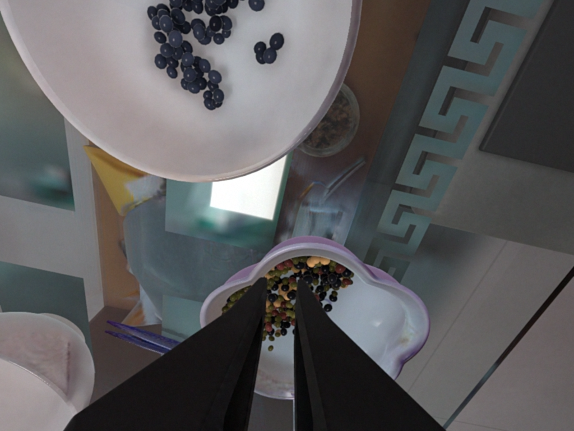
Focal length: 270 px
1. From where this photo was taken, how far away is the black beans at (198, 26)?
~12.6 centimeters
2. For this image, is the camera closer to the point at (241, 326) or not, when compared with the purple tweezers at (150, 342)?
yep
3. Distance between the point at (164, 23) and the point at (258, 45) please
~4.1 centimeters
4. Would you say the point at (258, 45) sits under 7 centimeters away from the camera?
nope
